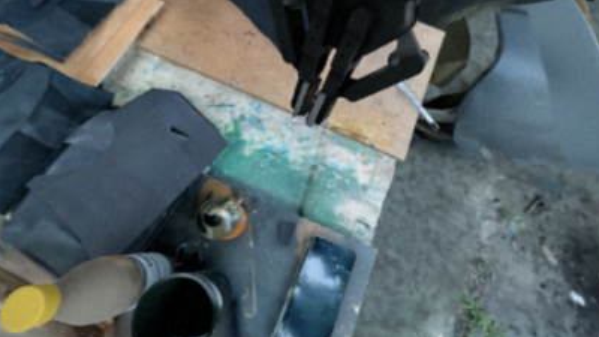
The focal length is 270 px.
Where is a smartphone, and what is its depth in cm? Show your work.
Pixel: (324, 294)
Edges: (288, 293), (339, 312)
Size in the image = √((339 − 288)² + (312 − 293)²) = 54 px
Actual size ≈ 7.7 cm
Depth = focal length × actual size / size in the image = 270 × 7.7 / 54 = 38.5 cm
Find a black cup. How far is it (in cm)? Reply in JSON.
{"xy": [183, 316], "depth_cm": 37.1}
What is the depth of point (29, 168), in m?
0.42
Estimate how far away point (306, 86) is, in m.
0.22
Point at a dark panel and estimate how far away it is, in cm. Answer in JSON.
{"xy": [128, 177], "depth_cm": 41.9}
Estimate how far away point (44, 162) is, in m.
0.42
